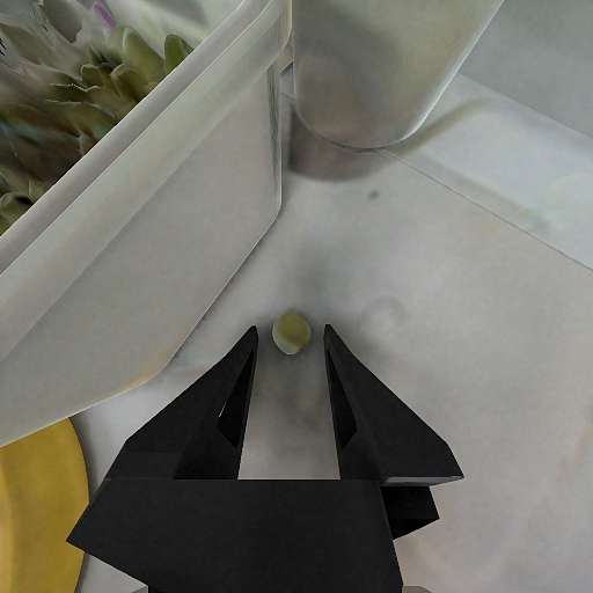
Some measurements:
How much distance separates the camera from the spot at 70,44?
Roughly 3.8 inches from the viewpoint.
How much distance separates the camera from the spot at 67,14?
Roughly 3.7 inches from the viewpoint.
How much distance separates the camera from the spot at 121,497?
Roughly 1.7 inches from the viewpoint.
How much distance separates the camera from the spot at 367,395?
Roughly 2.5 inches from the viewpoint.
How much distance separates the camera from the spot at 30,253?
Roughly 1.5 inches from the viewpoint.
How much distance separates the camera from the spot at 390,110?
Roughly 5.2 inches from the viewpoint.
